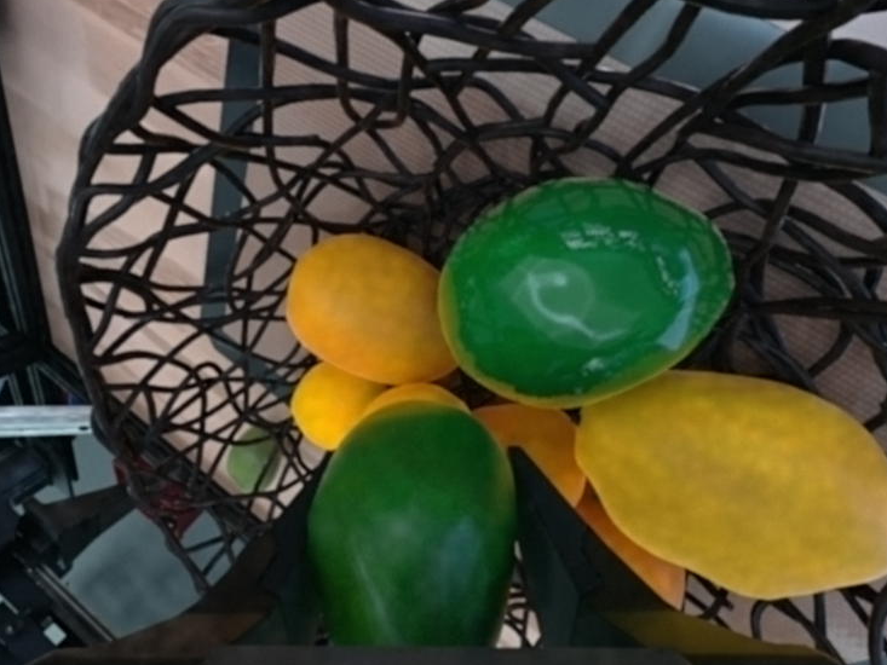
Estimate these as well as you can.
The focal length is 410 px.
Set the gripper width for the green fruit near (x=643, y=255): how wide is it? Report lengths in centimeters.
7.7
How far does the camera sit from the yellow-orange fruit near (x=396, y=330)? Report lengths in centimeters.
15.2
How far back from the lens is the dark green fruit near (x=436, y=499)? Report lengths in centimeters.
8.7
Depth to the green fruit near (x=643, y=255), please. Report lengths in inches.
3.9
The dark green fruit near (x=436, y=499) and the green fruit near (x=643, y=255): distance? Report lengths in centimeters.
7.4
